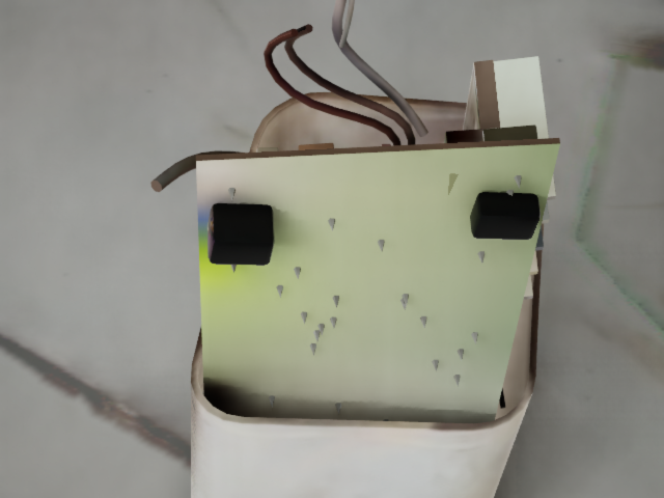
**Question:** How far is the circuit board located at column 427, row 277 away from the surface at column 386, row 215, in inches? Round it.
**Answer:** 1 inch

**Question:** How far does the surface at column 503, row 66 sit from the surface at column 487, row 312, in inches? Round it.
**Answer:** 2 inches

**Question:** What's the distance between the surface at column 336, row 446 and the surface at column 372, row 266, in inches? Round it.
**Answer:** 3 inches

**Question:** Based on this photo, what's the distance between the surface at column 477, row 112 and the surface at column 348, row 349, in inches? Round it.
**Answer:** 3 inches

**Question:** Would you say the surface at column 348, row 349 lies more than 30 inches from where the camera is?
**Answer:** No

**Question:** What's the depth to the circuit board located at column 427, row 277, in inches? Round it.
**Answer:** 21 inches

